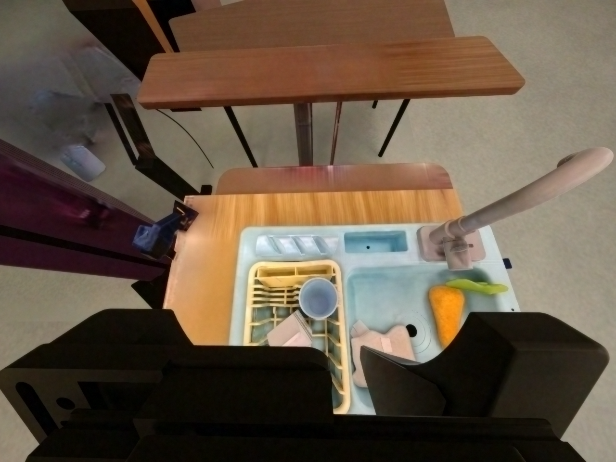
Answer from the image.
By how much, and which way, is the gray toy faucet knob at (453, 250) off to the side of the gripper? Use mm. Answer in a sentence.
Lining my fingers up with the gray toy faucet knob at (453, 250) takes a sideways move of 169 millimeters right.

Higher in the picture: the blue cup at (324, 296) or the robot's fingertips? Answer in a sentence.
In the picture, the blue cup at (324, 296) appears higher than the robot's fingertips.

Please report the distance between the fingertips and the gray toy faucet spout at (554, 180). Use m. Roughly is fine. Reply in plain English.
Straight-line range from the fingertips to the gray toy faucet spout at (554, 180): 0.22 meters.

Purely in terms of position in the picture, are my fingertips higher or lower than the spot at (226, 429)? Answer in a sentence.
The fingertips are higher in the picture.

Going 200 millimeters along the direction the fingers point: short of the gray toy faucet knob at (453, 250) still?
No.

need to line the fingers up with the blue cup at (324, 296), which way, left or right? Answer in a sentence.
For alignment with the blue cup at (324, 296), the direction of travel is right.

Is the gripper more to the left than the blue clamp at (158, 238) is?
No.

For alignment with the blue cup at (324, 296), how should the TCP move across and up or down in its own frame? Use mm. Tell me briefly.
It's 17 millimeters right and 58 millimeters down.

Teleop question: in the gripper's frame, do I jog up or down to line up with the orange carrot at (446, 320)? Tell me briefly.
The gripper should go down.

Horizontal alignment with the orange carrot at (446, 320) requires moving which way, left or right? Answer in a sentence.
With respect to the fingers, the orange carrot at (446, 320) is located on the right.

